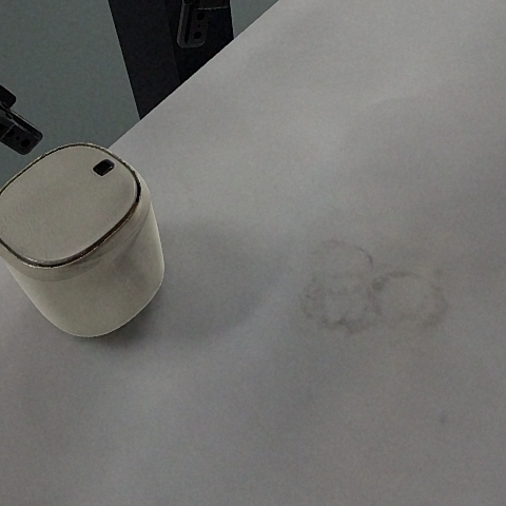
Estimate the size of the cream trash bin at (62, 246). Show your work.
Physical size ≈ 17.0 cm
Opposite edges: (31, 162), (139, 313)
Size in pixels = √((139 − 31)² + (313 − 162)²) = 186 px
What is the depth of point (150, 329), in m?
0.677
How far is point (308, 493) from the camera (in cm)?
56.9
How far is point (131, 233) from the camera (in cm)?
59.4
